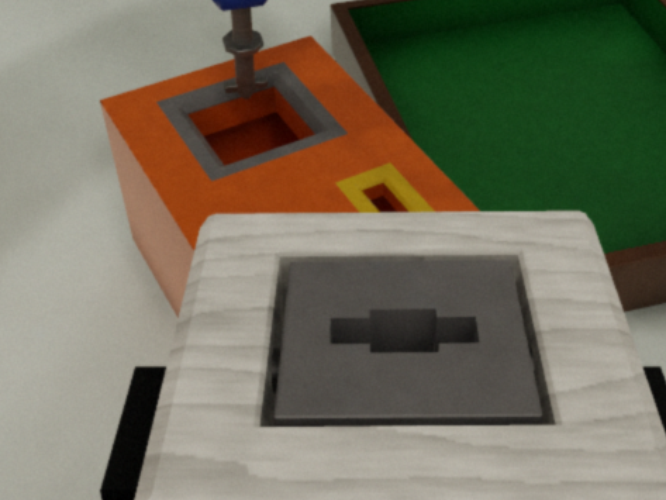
Euclidean the surface at <509, 342>–the surface at <107, 485> (cm):
4.4
the surface at <417, 207> z-depth (cm):
27.3
sensor-to-surface at <570, 219> distance (cm):
11.8
the surface at <107, 485>/the surface at <42, 111> farther from lens:
surface at <42, 111>
